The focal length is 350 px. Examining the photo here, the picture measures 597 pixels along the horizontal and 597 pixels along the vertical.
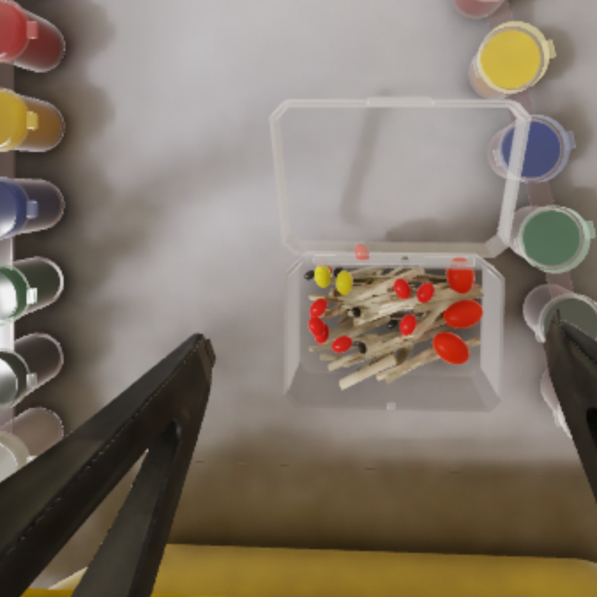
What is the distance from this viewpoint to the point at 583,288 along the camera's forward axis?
124 mm

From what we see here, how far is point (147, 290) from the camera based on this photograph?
0.16 meters

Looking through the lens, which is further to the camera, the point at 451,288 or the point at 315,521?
the point at 315,521

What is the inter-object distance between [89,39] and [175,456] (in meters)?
0.15

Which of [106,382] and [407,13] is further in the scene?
[106,382]

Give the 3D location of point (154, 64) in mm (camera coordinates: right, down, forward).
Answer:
(-56, -97, 130)

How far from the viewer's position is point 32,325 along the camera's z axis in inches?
7.11

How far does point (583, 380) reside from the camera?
0.08 meters

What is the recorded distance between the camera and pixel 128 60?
0.13m

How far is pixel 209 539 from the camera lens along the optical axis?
0.646 ft

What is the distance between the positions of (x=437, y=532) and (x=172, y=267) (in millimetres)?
156

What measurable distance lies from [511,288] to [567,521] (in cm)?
10.0

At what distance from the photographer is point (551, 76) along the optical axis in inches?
3.84

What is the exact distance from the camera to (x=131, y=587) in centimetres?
9.4

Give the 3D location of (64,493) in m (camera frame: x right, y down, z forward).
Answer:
(-0.032, 0.024, 0.070)

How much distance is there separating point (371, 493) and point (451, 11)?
199 mm
